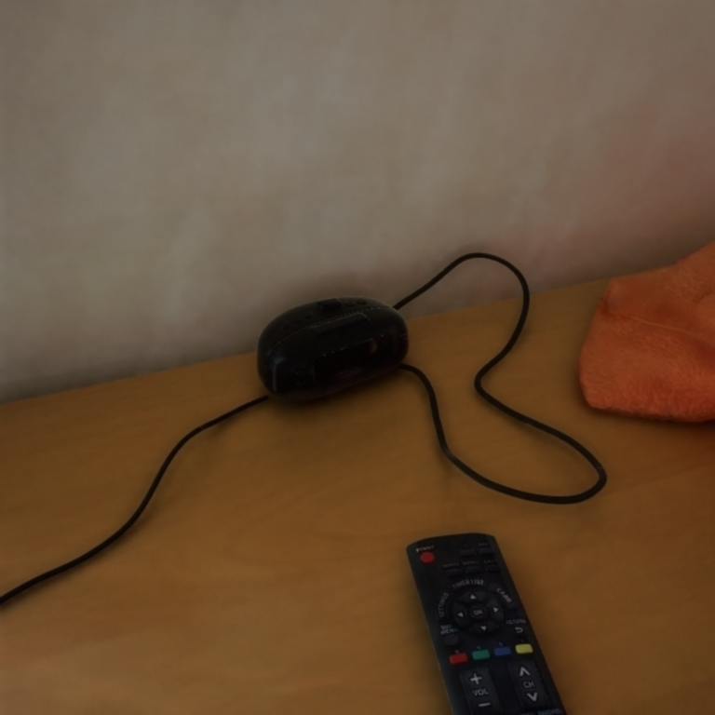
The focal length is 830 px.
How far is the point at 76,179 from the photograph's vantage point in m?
0.52

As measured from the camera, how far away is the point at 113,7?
1.540 ft

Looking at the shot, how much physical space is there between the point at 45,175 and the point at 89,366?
15.0 cm

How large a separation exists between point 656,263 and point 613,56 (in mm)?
217

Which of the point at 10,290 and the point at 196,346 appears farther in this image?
the point at 196,346

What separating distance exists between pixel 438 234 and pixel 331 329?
0.14m

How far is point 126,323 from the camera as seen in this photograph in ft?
1.95

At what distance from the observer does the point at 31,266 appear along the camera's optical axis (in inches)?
21.37

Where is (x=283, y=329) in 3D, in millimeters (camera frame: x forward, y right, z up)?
(571, -51, 19)

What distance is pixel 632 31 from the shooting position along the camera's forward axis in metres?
0.60

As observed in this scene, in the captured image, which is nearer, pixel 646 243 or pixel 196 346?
pixel 196 346

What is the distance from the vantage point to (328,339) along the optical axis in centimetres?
56.0

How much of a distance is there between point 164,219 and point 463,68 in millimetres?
228

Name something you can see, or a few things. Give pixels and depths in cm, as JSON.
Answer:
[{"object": "black cable", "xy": [110, 539], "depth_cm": 47.1}, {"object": "black remote control", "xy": [467, 570], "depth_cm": 43.2}]

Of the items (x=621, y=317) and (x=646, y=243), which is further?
(x=646, y=243)

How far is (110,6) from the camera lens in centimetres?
46.8

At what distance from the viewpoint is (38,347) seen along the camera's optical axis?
22.83 inches

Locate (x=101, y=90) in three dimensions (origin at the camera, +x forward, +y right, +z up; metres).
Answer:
(0.494, -0.152, 0.158)
